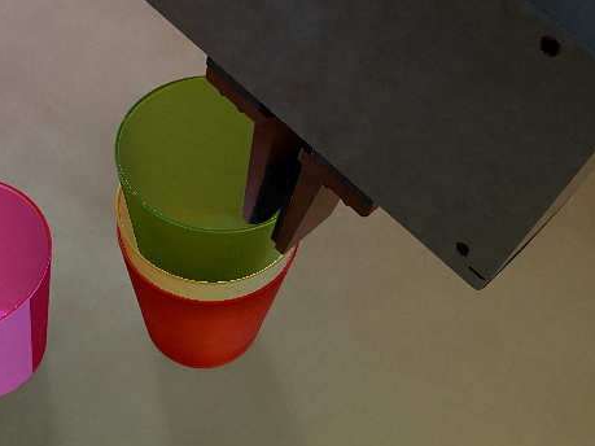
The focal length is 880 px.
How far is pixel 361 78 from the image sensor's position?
0.21 m

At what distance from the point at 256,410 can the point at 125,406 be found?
60 millimetres

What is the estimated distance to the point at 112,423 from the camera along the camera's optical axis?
397 millimetres

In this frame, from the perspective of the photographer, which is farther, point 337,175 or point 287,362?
point 287,362

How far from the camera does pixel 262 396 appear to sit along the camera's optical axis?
1.358ft

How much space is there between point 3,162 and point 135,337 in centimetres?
13.0

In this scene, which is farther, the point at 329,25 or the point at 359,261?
the point at 359,261

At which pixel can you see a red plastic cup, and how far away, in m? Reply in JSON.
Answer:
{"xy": [209, 328], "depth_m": 0.366}

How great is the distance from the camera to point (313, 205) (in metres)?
0.28

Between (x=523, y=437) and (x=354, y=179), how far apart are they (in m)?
0.23

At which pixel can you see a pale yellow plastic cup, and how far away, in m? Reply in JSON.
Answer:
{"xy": [127, 231], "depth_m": 0.366}

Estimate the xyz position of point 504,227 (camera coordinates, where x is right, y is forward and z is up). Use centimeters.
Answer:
(4.9, 21.0, -0.1)

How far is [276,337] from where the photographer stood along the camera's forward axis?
1.418 ft

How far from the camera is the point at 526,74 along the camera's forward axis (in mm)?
179

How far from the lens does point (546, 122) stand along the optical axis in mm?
183

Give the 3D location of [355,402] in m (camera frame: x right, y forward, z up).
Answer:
(0.027, 0.418, -0.084)

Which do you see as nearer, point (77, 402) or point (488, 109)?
point (488, 109)

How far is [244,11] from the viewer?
23.2 centimetres

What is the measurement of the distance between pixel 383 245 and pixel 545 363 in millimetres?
100
